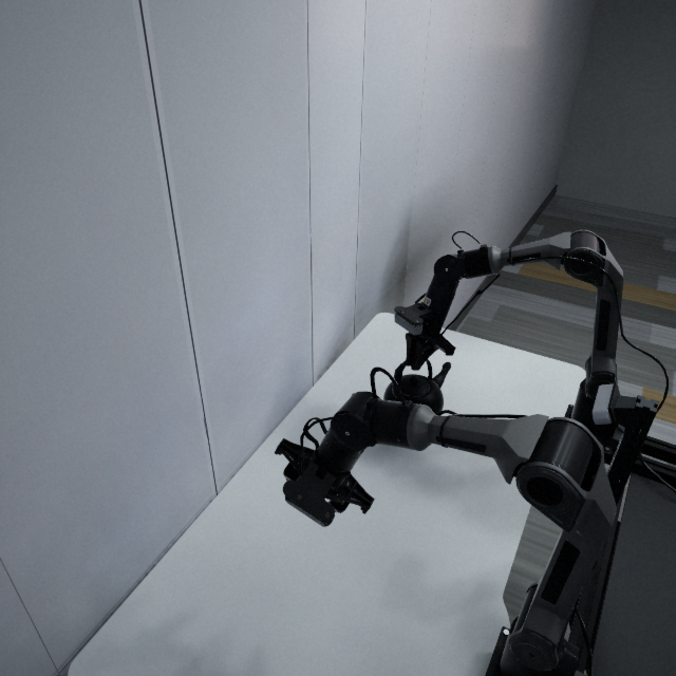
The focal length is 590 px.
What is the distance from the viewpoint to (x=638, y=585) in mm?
1036

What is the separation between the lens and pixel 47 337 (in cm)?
72.3

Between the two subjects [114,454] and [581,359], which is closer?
[114,454]

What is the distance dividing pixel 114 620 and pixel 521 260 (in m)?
0.957

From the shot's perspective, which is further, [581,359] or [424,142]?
[581,359]

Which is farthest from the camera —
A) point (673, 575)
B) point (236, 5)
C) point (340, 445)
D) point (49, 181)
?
point (673, 575)

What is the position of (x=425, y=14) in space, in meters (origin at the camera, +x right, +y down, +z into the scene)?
(0.244, -0.905, 1.656)

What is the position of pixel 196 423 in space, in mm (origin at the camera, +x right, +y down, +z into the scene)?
(-256, 154, 1074)

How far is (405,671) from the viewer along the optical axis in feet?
3.014

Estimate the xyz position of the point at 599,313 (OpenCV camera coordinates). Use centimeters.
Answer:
(50.7, -4.8, 114.8)

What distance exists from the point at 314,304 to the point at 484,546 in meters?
0.639

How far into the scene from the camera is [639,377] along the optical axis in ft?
9.009

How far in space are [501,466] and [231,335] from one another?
1.974 feet

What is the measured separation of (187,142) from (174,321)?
0.273 meters

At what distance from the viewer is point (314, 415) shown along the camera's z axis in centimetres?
139.6

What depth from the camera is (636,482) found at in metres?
1.231

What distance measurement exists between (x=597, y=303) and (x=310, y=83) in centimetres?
68.6

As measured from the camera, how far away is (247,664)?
92.3cm

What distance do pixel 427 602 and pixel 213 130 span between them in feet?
2.776

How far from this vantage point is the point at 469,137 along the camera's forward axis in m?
2.339

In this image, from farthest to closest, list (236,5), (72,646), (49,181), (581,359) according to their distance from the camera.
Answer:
(581,359) > (72,646) > (236,5) > (49,181)

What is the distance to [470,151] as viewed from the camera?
240.5 centimetres

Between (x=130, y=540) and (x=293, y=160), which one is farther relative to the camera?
(x=293, y=160)
